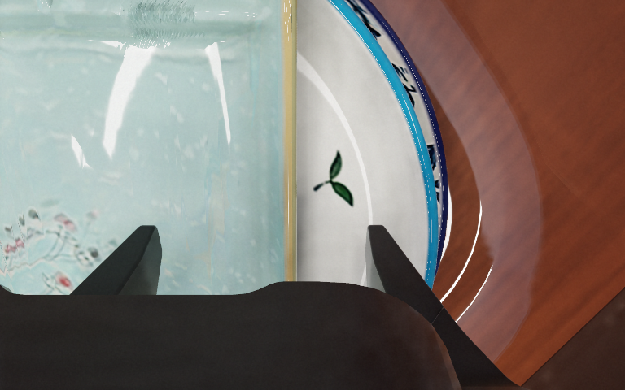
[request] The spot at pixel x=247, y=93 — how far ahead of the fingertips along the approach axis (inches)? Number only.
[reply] 1.4
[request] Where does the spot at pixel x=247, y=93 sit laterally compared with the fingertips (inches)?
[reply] 0.2 to the left
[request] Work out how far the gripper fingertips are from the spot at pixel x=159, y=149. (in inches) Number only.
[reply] 2.0
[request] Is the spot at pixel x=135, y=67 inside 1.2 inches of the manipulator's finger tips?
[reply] no
